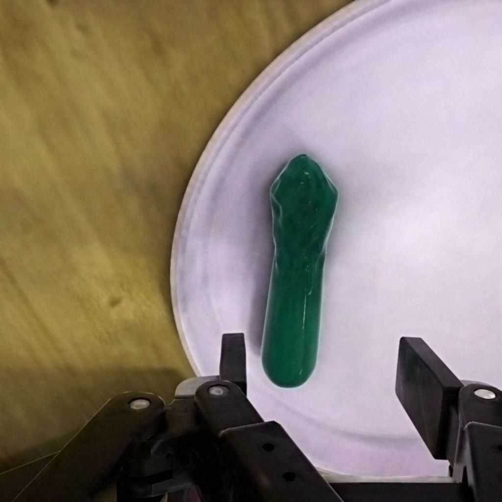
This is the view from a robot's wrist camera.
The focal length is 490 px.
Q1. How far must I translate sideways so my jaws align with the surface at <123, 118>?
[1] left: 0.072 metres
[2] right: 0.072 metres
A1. 1

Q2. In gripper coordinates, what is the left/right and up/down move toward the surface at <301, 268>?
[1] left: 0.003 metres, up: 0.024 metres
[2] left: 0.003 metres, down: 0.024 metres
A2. 1

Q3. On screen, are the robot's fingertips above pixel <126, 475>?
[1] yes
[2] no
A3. 1

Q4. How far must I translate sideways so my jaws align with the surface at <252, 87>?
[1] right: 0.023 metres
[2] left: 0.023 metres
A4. 2

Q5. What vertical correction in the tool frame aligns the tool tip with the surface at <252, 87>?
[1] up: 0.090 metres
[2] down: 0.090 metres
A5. 1

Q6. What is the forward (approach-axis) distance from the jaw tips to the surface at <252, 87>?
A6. 0.011 metres

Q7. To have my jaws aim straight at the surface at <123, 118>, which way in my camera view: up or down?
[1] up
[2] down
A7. 1

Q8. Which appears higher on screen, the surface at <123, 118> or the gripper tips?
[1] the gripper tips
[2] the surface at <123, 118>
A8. 2

